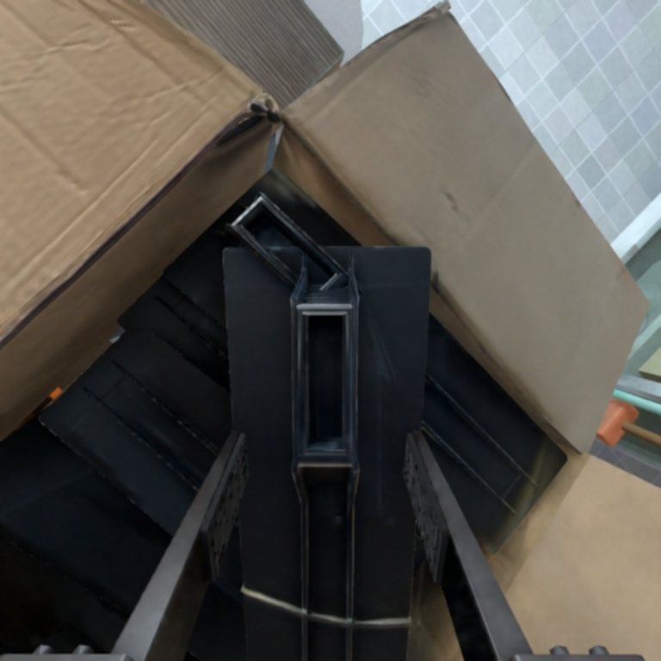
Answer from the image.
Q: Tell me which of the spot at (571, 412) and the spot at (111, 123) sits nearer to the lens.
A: spot at (111, 123)
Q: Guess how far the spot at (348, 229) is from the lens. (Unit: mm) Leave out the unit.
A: 258
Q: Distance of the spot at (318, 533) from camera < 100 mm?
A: no
